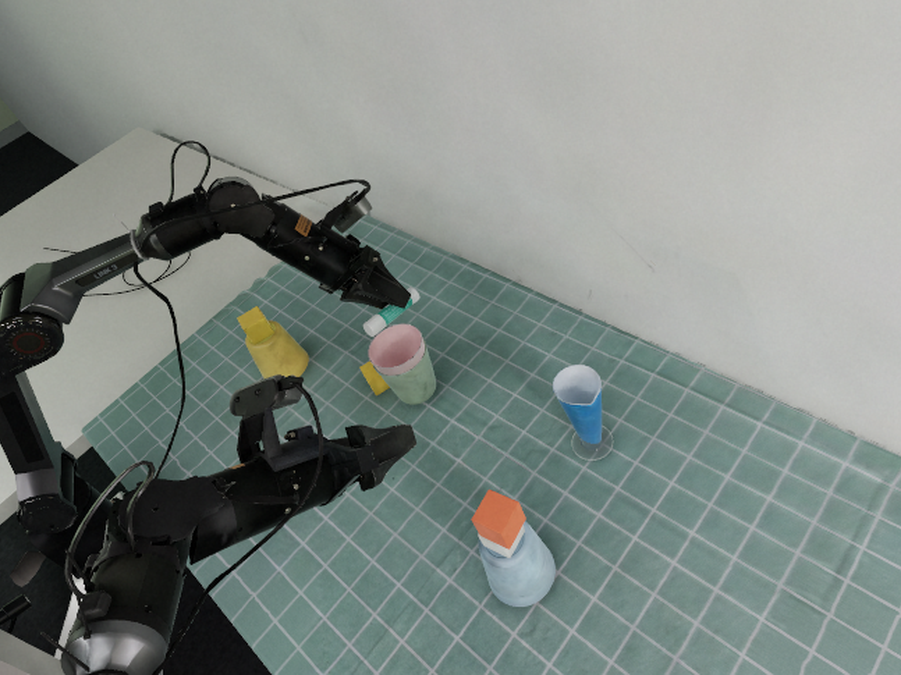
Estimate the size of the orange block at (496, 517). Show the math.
Physical size ≈ 4.8 cm
Endpoints: (477, 508), (520, 529)
Size in pixels = √((520 − 477)² + (529 − 508)²) = 48 px
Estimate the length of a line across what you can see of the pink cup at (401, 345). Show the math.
Physical size ≈ 7.8 cm
Endpoints: (374, 366), (420, 332)
Size in pixels = √((420 − 374)² + (366 − 332)²) = 57 px
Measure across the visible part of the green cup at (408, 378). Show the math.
Physical size ≈ 6.1 cm
Endpoints: (391, 388), (431, 367)
Size in pixels = √((431 − 391)² + (388 − 367)²) = 45 px
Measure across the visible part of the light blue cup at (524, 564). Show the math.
Physical size ≈ 7.4 cm
Endpoints: (487, 579), (551, 554)
Size in pixels = √((551 − 487)² + (579 − 554)²) = 69 px
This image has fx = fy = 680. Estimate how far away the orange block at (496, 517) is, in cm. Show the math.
Depth = focal length × physical size ÷ size in pixels = 680 × 4.8 ÷ 48 = 68.0 cm
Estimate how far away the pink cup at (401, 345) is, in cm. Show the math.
Depth = focal length × physical size ÷ size in pixels = 680 × 7.8 ÷ 57 = 93.1 cm
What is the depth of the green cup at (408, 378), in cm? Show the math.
Depth = focal length × physical size ÷ size in pixels = 680 × 6.1 ÷ 45 = 92.2 cm
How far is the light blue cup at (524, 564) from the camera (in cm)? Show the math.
Depth = focal length × physical size ÷ size in pixels = 680 × 7.4 ÷ 69 = 72.9 cm
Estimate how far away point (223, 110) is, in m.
1.520
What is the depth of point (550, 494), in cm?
80.9
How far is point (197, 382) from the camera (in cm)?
111.3
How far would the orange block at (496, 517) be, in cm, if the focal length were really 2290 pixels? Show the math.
Depth = focal length × physical size ÷ size in pixels = 2290 × 4.8 ÷ 48 = 229.0 cm
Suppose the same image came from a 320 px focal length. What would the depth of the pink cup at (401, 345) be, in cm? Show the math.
Depth = focal length × physical size ÷ size in pixels = 320 × 7.8 ÷ 57 = 43.8 cm
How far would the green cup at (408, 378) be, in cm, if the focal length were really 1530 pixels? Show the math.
Depth = focal length × physical size ÷ size in pixels = 1530 × 6.1 ÷ 45 = 207.4 cm
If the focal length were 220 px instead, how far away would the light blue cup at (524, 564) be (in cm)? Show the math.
Depth = focal length × physical size ÷ size in pixels = 220 × 7.4 ÷ 69 = 23.6 cm
